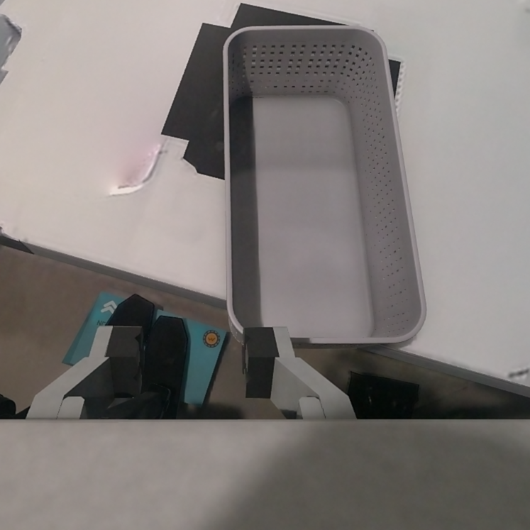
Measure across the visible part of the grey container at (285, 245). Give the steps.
Real size ≈ 8.7 cm
Opposite edges: (225, 188), (407, 185)
Size in pixels = √((407 − 225)² + (188 − 185)²) = 182 px
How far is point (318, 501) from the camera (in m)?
0.090
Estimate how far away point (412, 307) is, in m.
0.205
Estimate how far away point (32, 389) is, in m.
0.964
